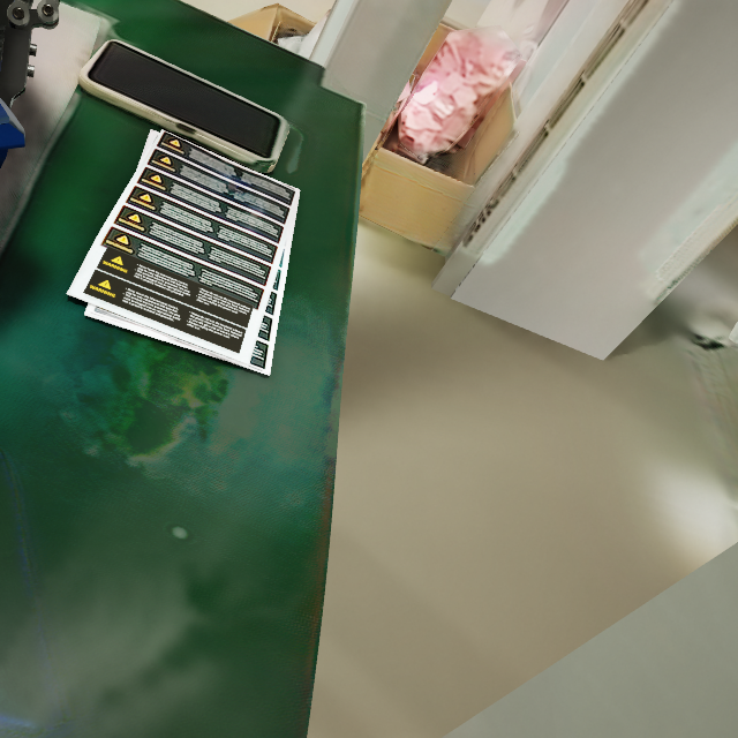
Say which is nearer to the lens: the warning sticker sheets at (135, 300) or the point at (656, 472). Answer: the warning sticker sheets at (135, 300)
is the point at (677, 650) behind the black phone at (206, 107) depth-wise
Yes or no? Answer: no
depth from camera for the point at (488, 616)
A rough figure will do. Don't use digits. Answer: one hundred fifty-six centimetres
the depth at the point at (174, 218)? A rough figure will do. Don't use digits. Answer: sixty-five centimetres
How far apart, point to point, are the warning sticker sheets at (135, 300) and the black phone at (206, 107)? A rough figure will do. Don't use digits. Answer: twenty-five centimetres
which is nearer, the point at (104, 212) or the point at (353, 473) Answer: the point at (104, 212)
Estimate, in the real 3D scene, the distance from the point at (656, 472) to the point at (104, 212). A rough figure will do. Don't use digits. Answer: one hundred seventy-two centimetres
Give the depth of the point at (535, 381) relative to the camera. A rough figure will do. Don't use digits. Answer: two hundred seven centimetres
